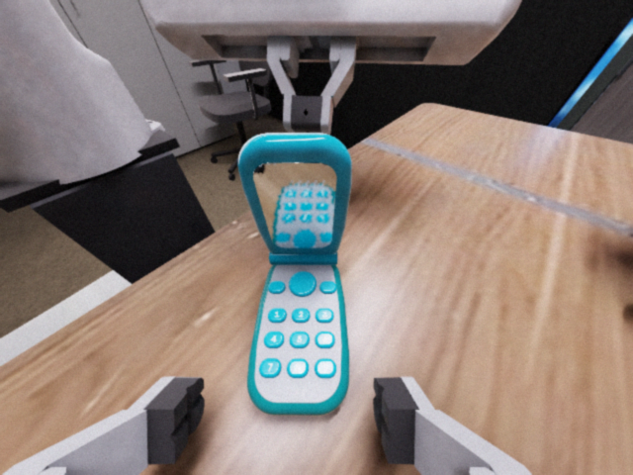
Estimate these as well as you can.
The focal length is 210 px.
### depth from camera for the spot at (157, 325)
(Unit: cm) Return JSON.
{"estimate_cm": 12.8}

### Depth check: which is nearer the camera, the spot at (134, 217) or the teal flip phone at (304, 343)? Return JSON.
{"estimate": "teal flip phone at (304, 343)"}

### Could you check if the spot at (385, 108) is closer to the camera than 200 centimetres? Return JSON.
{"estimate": true}

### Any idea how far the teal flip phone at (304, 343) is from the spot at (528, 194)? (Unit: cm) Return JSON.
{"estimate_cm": 25.7}

